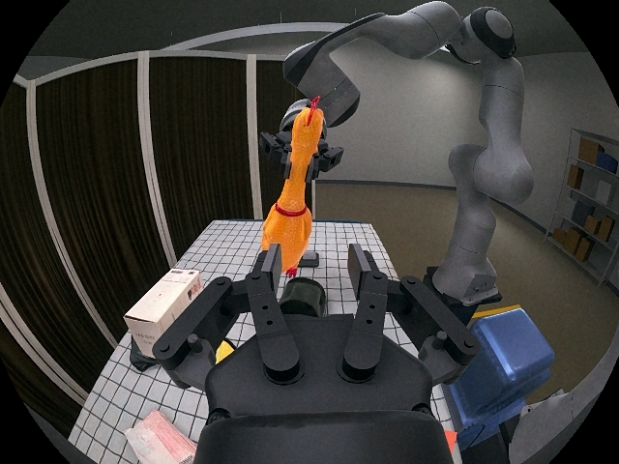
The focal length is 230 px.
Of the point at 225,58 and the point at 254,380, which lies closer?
the point at 254,380

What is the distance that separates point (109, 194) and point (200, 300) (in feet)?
3.018

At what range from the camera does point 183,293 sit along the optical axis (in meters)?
0.410

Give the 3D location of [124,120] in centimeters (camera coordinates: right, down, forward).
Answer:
(-68.9, -41.5, 58.5)

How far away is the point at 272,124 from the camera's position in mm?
1060

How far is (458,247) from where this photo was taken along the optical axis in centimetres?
48.4

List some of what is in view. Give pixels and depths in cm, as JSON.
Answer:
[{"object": "orange rubber chicken", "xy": [280, 223], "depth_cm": 30.3}]

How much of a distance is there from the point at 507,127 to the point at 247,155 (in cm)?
106.3

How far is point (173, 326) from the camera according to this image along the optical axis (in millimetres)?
82

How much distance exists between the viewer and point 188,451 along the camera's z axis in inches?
7.65

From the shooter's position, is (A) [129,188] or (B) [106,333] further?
(B) [106,333]

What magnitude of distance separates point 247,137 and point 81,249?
3.048 ft

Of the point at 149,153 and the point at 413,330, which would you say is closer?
the point at 413,330

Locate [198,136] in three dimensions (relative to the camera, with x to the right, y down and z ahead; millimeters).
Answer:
(-476, -410, 851)

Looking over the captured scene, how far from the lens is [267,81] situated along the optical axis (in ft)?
3.121

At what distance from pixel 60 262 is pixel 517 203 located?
56.30 inches

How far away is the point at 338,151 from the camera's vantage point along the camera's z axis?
320 millimetres

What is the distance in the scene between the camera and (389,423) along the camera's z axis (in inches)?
1.27
